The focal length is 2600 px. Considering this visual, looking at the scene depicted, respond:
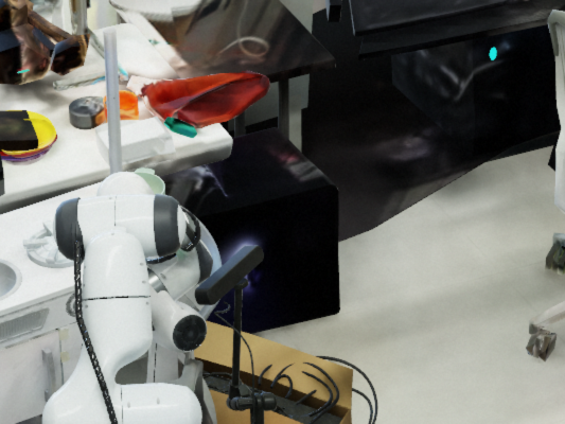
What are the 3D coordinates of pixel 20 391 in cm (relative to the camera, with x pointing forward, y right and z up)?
(501.3, -50.5, -34.7)

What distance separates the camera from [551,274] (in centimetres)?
659.1

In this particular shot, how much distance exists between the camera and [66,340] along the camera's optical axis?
501.4 centimetres

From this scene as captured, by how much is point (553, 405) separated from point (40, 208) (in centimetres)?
153.7

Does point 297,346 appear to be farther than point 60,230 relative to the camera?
Yes

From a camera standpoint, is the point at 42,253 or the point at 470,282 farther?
the point at 470,282

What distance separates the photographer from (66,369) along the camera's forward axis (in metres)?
5.05

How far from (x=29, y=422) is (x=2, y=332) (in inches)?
13.85

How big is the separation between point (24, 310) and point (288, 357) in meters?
0.91

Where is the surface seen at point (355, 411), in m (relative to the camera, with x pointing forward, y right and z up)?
(6.106, 0.172, -0.470)

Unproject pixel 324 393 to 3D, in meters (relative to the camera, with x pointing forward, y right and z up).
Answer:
(5.592, 0.091, -0.392)

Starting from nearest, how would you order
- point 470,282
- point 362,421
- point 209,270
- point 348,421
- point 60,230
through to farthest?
1. point 60,230
2. point 209,270
3. point 348,421
4. point 362,421
5. point 470,282

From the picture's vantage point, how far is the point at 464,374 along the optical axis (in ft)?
20.44

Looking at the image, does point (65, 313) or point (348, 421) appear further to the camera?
point (348, 421)

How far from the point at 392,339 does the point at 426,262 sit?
35.4 centimetres

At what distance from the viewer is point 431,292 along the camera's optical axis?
6.52 m

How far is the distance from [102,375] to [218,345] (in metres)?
1.59

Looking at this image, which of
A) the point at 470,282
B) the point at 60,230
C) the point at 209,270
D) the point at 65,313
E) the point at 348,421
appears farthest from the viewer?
the point at 470,282

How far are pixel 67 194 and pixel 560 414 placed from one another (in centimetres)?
148.1

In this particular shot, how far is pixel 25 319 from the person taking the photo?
4.93m

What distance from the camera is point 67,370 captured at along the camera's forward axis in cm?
505.1

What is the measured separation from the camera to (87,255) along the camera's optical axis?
4191 mm

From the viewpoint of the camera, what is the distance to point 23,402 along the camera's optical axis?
5.03m
